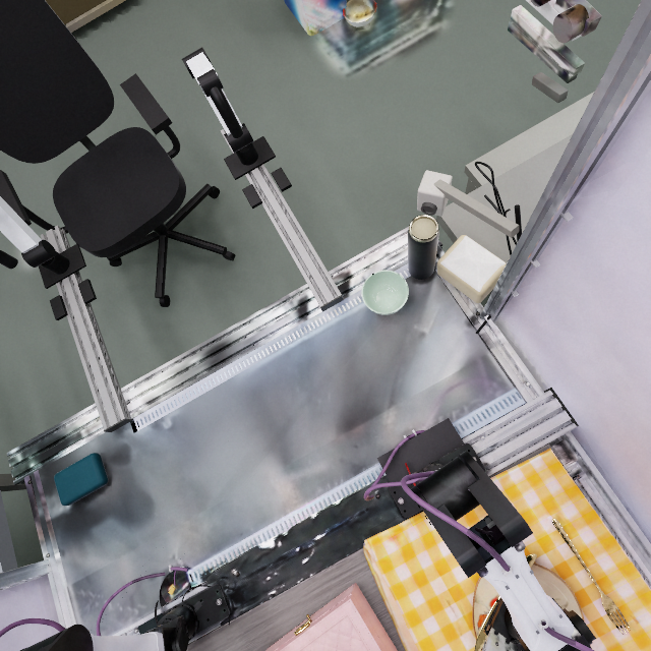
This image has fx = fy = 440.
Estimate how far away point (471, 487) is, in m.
0.537
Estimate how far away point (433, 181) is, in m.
0.748
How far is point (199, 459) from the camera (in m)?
1.048
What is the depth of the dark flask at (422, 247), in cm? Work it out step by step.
Actual size ≈ 6.0 cm
Edge pixels: (408, 247), (437, 247)
Apparent size = 437 - 408 = 29 px
Depth = focal length * actual size / apparent size = 440 * 6.0 / 29 = 91.0 cm
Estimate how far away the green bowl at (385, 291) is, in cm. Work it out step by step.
Actual size ≈ 10.9 cm
Edge pixels: (369, 308), (401, 275)
Apparent size = sqrt((401 - 369)^2 + (308 - 275)^2) = 46 px
Depth = focal length * actual size / apparent size = 440 * 10.9 / 46 = 104.3 cm
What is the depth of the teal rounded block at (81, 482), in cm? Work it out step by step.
Actual size ≈ 8.4 cm
Edge pixels: (72, 464), (88, 494)
Apparent size = sqrt((88 - 72)^2 + (494 - 464)^2) = 34 px
Depth = focal length * actual size / apparent size = 440 * 8.4 / 34 = 108.7 cm
